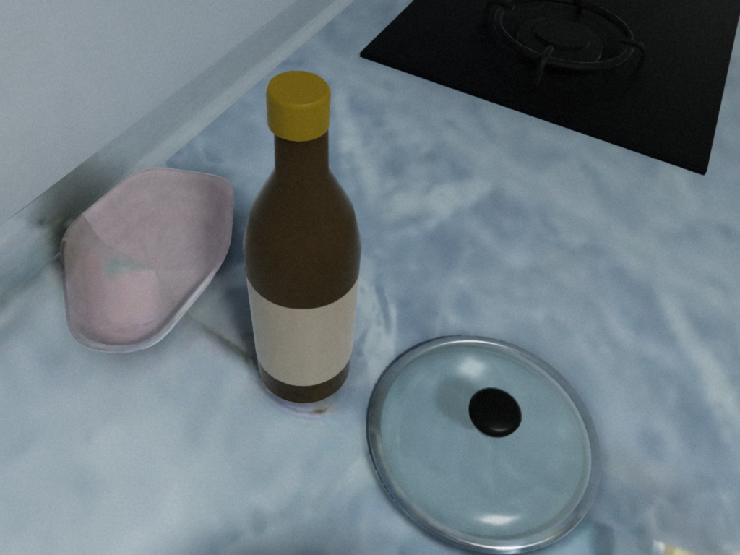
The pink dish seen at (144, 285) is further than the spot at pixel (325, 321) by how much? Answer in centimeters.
13.2 cm farther.
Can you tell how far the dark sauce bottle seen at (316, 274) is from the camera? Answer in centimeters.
33.2 cm from the camera.
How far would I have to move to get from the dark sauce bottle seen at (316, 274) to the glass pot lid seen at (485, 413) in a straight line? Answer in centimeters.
Looks like 15.5 cm.
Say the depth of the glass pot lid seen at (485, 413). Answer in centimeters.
39.9 cm from the camera.
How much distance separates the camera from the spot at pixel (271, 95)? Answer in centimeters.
It's about 27.0 cm away.
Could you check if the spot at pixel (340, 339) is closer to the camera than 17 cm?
No.
